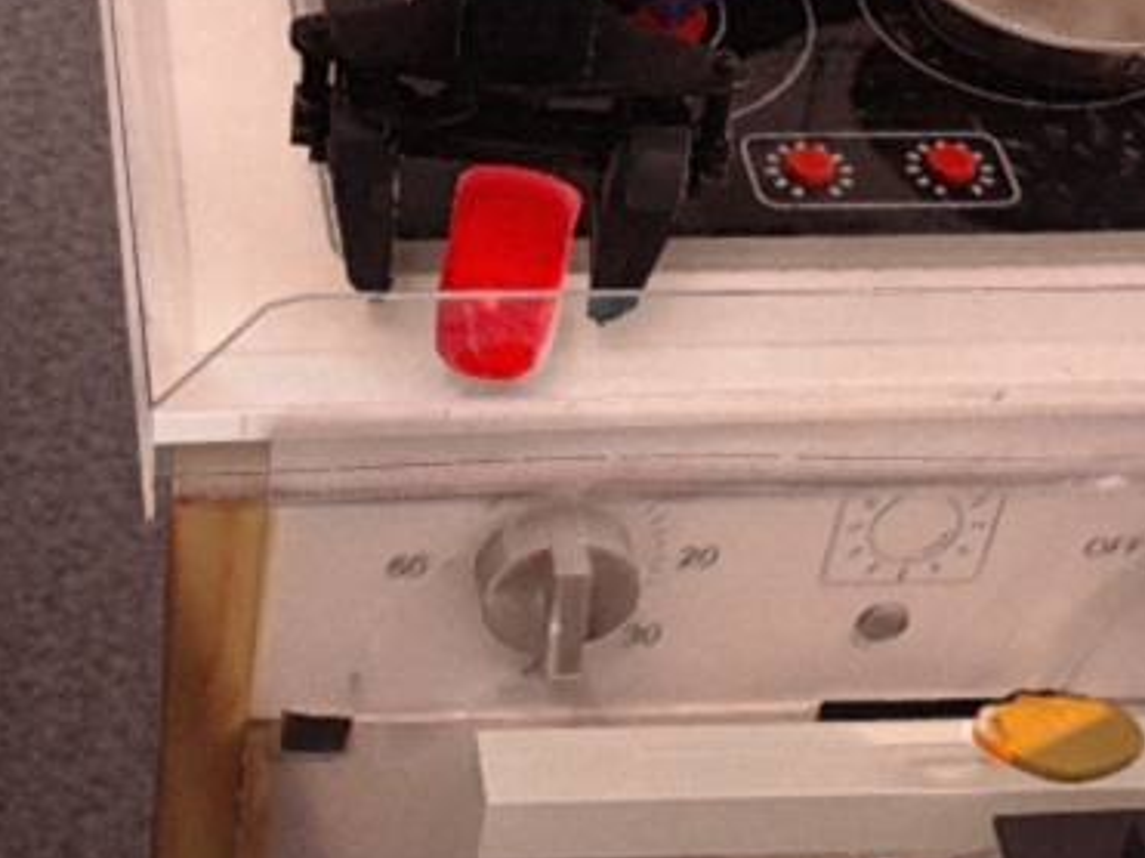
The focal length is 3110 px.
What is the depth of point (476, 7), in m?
0.66
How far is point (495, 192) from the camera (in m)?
0.73
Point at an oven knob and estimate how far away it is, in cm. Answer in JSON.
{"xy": [563, 606], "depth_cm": 74.9}
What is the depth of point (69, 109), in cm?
181.6
